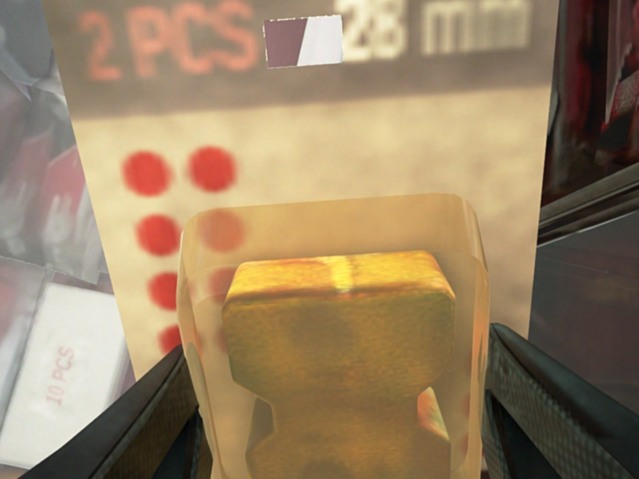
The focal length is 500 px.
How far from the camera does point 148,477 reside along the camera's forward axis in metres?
0.069

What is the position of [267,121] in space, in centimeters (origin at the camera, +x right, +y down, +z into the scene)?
(-1.0, -2.2, 9.5)

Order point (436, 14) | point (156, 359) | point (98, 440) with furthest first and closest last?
point (156, 359) → point (436, 14) → point (98, 440)

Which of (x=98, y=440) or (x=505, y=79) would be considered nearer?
(x=98, y=440)

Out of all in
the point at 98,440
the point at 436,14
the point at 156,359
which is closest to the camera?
the point at 98,440

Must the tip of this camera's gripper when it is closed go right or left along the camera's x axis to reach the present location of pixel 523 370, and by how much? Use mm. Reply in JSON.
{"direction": "right", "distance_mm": 28}

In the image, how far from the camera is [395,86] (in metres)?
0.092

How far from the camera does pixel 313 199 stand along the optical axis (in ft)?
0.329

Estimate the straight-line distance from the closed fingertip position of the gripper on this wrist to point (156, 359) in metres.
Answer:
0.044

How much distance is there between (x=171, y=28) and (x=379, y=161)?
0.045m

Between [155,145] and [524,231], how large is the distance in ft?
0.251

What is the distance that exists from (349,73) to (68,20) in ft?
0.167

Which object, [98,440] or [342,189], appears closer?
[98,440]

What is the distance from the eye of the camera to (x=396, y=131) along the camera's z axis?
0.313 ft

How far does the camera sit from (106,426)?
0.225 feet

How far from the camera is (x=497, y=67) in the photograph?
91mm

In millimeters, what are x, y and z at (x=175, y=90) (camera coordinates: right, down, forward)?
(-27, -28, 92)

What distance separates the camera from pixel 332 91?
3.64 inches

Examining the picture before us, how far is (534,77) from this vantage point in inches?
3.61

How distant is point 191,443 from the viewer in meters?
0.093

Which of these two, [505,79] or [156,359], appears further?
[156,359]

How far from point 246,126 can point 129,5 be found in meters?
0.029

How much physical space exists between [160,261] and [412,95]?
6.1 centimetres

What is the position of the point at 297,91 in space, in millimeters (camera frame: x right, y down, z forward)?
(-4, -28, 93)

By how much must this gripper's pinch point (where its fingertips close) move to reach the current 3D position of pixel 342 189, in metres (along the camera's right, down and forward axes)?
(0.001, -0.034, 0.001)
